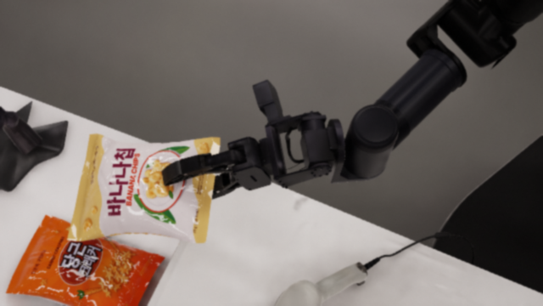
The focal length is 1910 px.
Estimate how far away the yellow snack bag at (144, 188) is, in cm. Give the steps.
Physical size ≈ 22.9 cm
Edges: (78, 187), (212, 191)
Size in pixels = sqrt((212 - 78)^2 + (191 - 187)^2) = 134 px
Distance from the camera = focal length * physical size / size in pixels = 1910 * 22.9 / 134 = 326.4 cm
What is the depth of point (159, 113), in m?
4.235
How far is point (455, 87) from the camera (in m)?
3.107
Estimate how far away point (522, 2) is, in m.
2.997
